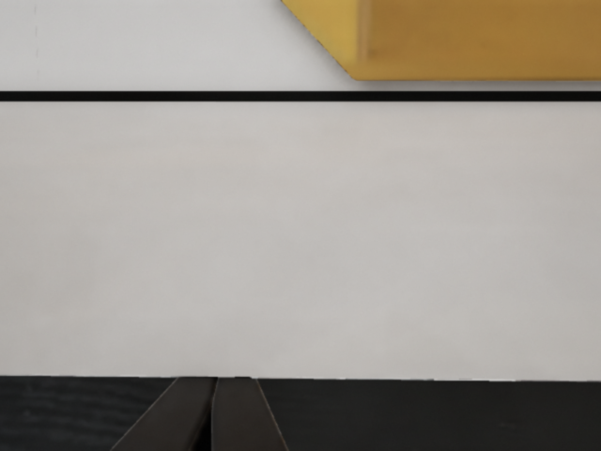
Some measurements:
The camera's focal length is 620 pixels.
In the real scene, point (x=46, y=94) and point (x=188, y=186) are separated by 0.07 meters, point to point.
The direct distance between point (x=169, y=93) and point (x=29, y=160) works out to 0.04 meters.
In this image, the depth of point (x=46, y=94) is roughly 0.17 meters.
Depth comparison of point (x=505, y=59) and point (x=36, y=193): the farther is point (x=505, y=59).
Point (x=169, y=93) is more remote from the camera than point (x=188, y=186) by 0.04 meters.
